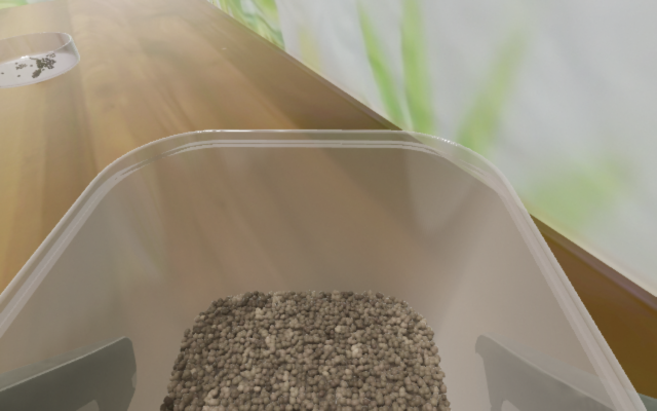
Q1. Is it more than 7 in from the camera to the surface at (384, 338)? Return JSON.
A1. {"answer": false}

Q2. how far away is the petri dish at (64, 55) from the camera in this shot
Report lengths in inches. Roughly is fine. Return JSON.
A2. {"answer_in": 13}

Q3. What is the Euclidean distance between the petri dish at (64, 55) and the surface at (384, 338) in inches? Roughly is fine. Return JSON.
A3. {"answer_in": 15}

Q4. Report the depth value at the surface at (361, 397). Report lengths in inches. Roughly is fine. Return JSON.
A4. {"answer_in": 4}

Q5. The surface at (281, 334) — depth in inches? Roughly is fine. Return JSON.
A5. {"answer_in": 5}

